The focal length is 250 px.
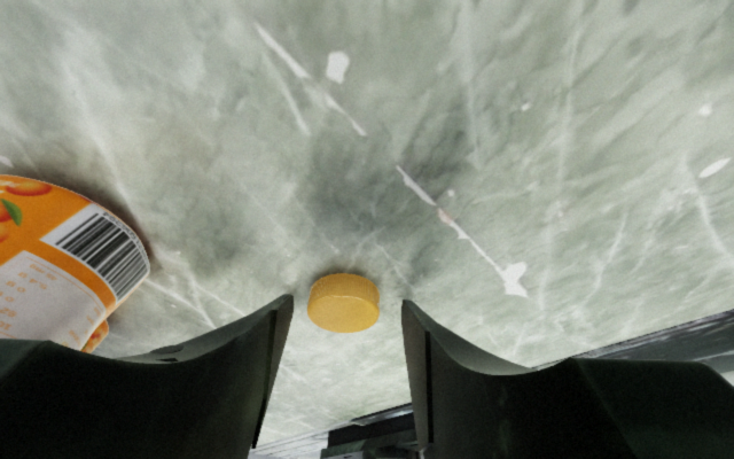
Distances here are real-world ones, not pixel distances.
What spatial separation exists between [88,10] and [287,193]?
69 millimetres

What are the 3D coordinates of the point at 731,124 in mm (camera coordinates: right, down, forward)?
(122, -35, 86)

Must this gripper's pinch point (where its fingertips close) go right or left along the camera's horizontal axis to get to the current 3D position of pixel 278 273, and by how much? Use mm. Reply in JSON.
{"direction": "left", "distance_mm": 38}

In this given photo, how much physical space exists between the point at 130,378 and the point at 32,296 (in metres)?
0.068

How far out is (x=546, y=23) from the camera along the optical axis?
6.9 cm

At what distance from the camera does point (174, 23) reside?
6.9 cm

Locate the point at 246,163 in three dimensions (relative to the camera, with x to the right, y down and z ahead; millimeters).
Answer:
(-45, -25, 95)

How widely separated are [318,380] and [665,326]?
26.3 centimetres

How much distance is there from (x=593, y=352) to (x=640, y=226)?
13.0 centimetres

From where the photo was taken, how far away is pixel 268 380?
4.40 inches

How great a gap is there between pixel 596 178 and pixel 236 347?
14.6cm

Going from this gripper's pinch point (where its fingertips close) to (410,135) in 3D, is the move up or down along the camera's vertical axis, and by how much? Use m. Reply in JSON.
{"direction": "up", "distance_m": 0.069}

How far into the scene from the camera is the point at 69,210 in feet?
0.303

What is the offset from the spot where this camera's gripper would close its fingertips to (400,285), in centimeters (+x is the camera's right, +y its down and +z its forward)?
(2.9, -0.6, 0.1)

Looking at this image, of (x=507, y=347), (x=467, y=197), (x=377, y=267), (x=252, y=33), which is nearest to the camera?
(x=252, y=33)

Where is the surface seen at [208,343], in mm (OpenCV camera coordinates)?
(-48, 35, 77)

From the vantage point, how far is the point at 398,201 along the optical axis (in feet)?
0.347

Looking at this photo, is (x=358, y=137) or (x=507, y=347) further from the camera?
(x=507, y=347)

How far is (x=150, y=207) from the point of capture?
0.108m

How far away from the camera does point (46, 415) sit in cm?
3.4

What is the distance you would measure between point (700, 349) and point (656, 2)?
0.254 m

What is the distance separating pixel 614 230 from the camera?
11.6cm

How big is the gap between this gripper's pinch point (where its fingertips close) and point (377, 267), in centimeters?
2.4

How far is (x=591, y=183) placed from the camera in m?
0.100

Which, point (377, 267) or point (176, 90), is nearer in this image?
point (176, 90)

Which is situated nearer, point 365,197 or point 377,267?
point 365,197

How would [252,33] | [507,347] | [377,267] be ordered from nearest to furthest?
[252,33] < [377,267] < [507,347]
